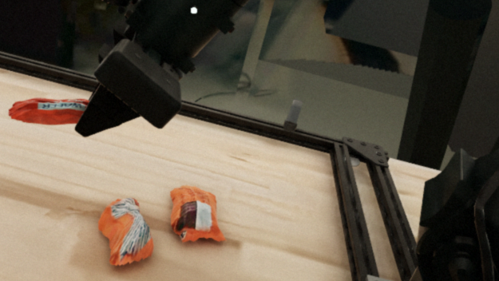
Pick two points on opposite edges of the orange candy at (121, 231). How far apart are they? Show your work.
Actual size ≈ 4.0 cm
Endpoints: (106, 237), (146, 223)
Size in pixels = √((146 - 106)² + (237 - 223)²) = 42 px
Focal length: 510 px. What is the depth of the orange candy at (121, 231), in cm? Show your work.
Depth = focal length · actual size / size in pixels = 510 · 4.0 / 42 = 48.6 cm
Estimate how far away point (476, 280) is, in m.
0.322
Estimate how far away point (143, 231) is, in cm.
47.0
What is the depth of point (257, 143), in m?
0.717
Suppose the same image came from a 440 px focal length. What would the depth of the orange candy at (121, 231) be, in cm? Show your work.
Depth = focal length · actual size / size in pixels = 440 · 4.0 / 42 = 41.9 cm
